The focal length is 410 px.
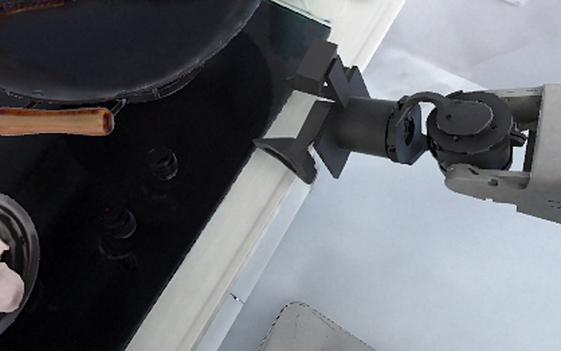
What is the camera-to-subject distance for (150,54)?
0.545 meters

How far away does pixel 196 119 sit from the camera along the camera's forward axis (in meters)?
0.587

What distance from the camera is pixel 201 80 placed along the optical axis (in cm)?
60.9

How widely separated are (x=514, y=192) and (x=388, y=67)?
4.692ft

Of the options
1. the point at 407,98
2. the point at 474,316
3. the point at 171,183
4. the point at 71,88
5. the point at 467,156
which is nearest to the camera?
the point at 467,156

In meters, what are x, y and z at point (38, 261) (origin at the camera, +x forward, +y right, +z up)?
(0.512, -0.314, -0.110)

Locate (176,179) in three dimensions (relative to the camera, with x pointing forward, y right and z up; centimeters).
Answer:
(55.7, -14.5, -0.5)

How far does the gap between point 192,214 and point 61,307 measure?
0.646 ft

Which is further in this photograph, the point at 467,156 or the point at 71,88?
the point at 71,88

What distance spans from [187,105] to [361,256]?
1.004 meters

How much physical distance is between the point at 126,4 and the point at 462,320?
4.352 feet

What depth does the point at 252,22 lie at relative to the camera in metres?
0.645

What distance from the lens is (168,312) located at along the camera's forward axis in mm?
505

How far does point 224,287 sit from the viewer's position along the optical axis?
0.515 m

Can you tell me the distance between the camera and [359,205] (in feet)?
4.898

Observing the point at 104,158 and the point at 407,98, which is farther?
the point at 104,158

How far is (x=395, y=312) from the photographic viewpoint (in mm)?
1381

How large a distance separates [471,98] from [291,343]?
90.7 centimetres

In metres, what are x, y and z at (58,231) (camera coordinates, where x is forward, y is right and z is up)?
(0.527, -0.296, -0.074)

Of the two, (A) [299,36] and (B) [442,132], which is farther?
(A) [299,36]

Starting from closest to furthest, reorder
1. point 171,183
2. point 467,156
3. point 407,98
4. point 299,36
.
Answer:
point 467,156, point 407,98, point 171,183, point 299,36

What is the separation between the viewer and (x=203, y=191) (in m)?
0.552

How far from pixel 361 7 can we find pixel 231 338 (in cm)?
107.1
